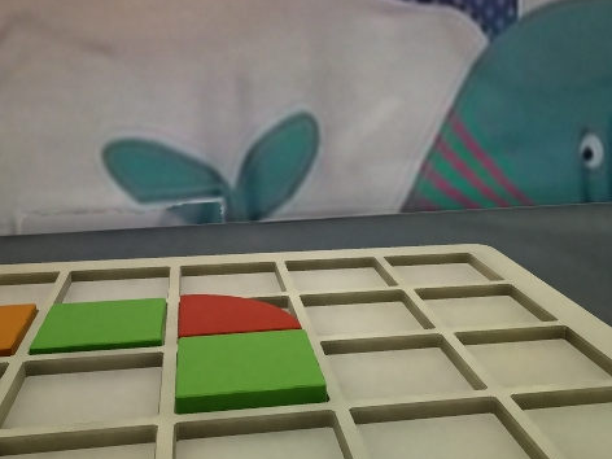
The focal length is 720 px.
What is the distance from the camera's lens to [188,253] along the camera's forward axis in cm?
24.5

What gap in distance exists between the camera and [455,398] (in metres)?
0.13

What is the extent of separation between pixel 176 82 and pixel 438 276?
0.13m

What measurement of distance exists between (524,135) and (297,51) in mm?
108

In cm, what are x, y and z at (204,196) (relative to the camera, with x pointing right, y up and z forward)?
(-4.0, 1.3, 28.6)

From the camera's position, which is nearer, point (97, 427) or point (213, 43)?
point (97, 427)

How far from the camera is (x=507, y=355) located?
0.15m

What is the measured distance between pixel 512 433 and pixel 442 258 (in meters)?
0.10

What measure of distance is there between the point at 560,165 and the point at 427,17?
0.09 m

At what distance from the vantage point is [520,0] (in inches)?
11.82

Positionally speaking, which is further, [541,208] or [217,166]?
[541,208]

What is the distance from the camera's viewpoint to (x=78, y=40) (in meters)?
0.26

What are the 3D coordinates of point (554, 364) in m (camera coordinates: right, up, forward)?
(0.052, -0.028, 0.149)

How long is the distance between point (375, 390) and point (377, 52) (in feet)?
0.60

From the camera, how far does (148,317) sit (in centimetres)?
16.5

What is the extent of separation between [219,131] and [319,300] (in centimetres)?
11.9

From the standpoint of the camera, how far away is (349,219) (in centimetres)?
29.0

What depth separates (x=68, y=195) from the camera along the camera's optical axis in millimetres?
274

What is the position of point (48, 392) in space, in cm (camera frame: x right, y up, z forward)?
(-4.9, -3.1, 14.0)

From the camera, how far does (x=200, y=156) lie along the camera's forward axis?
0.926ft

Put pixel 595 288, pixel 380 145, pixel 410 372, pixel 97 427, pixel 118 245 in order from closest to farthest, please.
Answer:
pixel 97 427
pixel 410 372
pixel 595 288
pixel 118 245
pixel 380 145

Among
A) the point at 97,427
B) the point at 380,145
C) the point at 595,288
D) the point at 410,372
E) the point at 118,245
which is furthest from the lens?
the point at 380,145

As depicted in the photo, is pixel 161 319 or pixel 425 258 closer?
pixel 161 319
